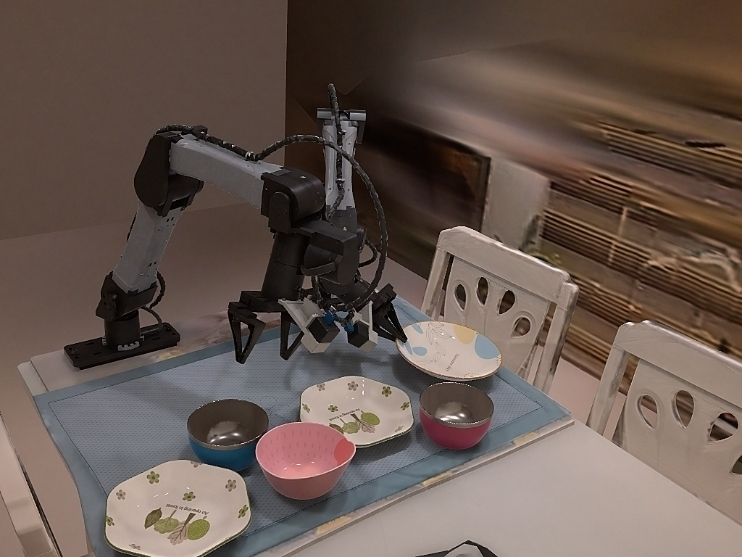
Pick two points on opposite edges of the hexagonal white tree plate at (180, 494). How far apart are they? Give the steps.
True span ≈ 18.7 cm
Edge pixels: (105, 508), (250, 508)
Apparent span = 250 - 105 = 145 px
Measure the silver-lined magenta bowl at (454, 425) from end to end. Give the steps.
True span ≈ 11.4 cm
Edge pixels: (418, 410), (491, 421)
Apparent span = √((491 - 418)² + (421 - 410)²) = 74 px
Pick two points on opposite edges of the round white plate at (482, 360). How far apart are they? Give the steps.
True span ≈ 19.8 cm
Edge pixels: (395, 340), (502, 361)
Apparent span = √((502 - 395)² + (361 - 340)²) = 109 px
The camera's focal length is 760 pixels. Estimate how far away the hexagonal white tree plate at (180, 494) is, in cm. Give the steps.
Distance = focal length × true span / apparent span = 760 × 18.7 / 145 = 98.0 cm
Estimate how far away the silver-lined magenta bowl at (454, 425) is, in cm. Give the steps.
Distance = focal length × true span / apparent span = 760 × 11.4 / 74 = 117.1 cm
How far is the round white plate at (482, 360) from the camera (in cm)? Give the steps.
Distance = focal length × true span / apparent span = 760 × 19.8 / 109 = 138.1 cm
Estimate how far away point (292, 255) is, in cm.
108.2
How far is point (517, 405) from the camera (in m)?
1.329
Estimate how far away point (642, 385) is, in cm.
131.6
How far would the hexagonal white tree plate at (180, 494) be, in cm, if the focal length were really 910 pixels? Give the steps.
Distance = focal length × true span / apparent span = 910 × 18.7 / 145 = 117.4 cm
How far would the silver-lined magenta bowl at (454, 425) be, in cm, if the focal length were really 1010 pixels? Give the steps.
Distance = focal length × true span / apparent span = 1010 × 11.4 / 74 = 155.6 cm
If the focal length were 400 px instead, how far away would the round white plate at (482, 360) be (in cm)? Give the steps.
Distance = focal length × true span / apparent span = 400 × 19.8 / 109 = 72.7 cm
